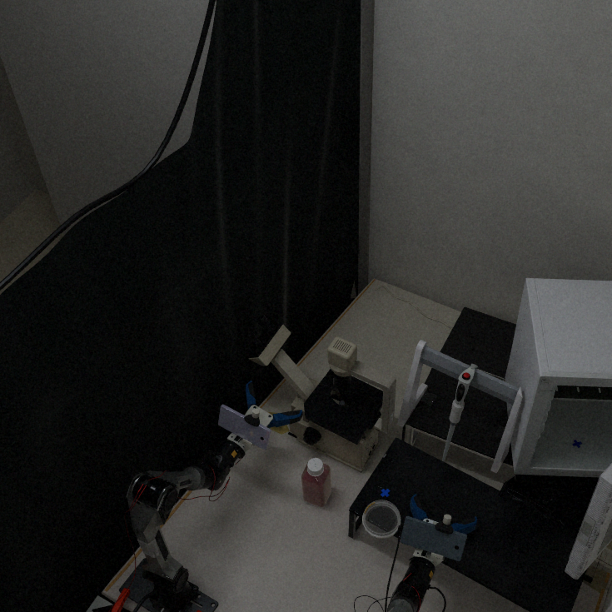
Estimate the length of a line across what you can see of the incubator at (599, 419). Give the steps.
True span ≈ 64.0 cm
Endpoints: (594, 559), (604, 280)
Span in the image = sqrt((604 - 594)^2 + (559 - 280)^2) = 279 px
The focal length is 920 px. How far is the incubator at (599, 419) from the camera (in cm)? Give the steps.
Distance = focal length * true span / span in the image = 920 * 64.0 / 279 = 211.0 cm
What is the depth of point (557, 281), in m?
2.209
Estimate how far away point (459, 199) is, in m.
2.510
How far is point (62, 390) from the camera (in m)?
1.998
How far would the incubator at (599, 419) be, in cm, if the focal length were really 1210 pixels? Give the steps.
Distance = focal length * true span / span in the image = 1210 * 64.0 / 279 = 277.6 cm
